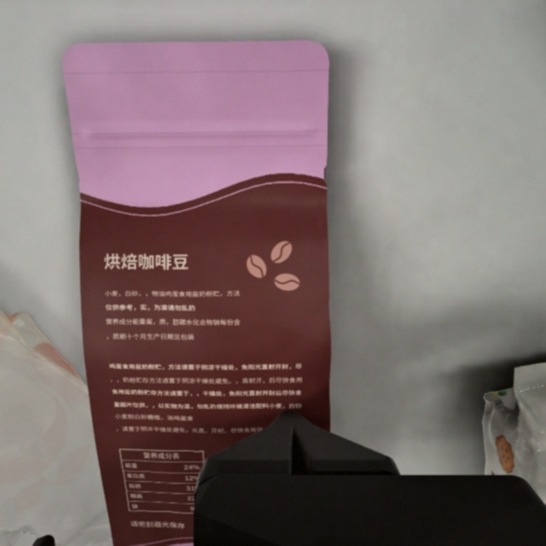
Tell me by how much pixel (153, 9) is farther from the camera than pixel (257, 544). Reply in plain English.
I'd say 8.2 centimeters.

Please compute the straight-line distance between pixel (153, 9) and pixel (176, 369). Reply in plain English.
They're about 12.9 centimeters apart.

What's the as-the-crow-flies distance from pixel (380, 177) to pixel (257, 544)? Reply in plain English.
~14.2 centimeters

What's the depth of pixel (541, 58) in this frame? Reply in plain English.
Somewhere near 17.5 centimeters.

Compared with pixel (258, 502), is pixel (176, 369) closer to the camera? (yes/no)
No.

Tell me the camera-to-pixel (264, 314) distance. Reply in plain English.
I'd estimate 16.9 centimeters.

